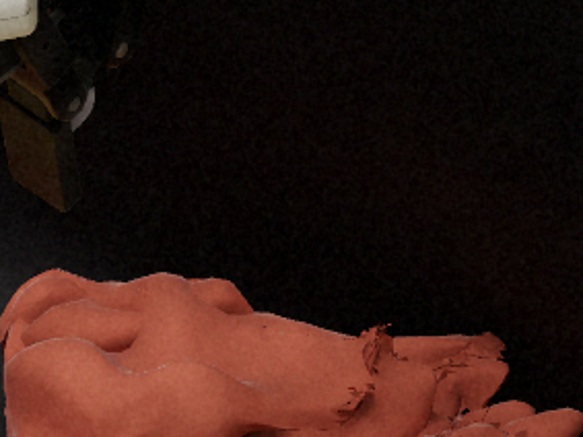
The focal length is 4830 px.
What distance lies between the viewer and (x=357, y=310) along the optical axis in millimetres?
1717

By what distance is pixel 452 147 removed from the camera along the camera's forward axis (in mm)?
1602

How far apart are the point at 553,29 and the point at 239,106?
0.574ft

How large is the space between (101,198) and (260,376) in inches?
6.20

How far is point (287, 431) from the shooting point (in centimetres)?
157.1

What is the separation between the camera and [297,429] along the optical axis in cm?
157.2

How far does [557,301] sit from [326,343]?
8.4cm

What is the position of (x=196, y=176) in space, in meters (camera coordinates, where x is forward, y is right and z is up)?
(1.704, -0.033, 0.015)

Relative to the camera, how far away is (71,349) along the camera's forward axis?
158.5cm

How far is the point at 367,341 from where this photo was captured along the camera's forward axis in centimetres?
159.7

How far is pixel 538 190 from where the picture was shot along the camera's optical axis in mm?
1583

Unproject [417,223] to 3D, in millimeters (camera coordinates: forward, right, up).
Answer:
(1657, 43, -2)

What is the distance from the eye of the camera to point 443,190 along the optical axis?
64.08 inches

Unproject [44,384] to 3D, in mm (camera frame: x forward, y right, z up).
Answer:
(1585, -81, -54)

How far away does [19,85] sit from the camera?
1307 millimetres

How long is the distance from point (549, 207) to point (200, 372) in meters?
0.129
